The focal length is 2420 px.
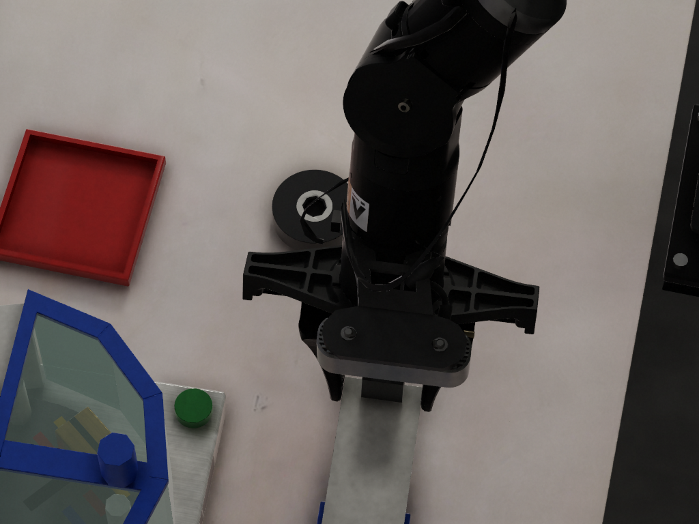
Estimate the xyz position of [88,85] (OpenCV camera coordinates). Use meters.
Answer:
(-0.166, -0.112, 1.536)

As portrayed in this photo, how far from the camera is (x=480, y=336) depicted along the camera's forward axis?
145.5cm

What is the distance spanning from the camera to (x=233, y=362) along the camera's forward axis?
56.88 inches

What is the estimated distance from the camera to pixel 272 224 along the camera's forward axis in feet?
4.888

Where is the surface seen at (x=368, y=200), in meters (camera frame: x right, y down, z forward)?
(0.010, -0.032, 1.271)

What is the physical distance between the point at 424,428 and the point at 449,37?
32.0 cm

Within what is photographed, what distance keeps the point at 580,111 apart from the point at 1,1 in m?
0.380

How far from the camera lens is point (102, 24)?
61.33 inches

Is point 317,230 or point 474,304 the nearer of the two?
point 474,304

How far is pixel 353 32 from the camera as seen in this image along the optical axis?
155.7 centimetres

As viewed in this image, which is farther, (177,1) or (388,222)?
(177,1)

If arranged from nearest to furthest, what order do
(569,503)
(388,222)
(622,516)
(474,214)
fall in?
(388,222), (569,503), (474,214), (622,516)

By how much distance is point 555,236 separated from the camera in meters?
1.488

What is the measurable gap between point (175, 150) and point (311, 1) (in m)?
0.141

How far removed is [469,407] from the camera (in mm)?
1432

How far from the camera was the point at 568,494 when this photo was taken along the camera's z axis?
140.7 cm

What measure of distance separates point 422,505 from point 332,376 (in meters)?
0.095

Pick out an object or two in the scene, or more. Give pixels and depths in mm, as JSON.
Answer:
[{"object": "tray", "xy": [83, 209], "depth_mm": 1489}]
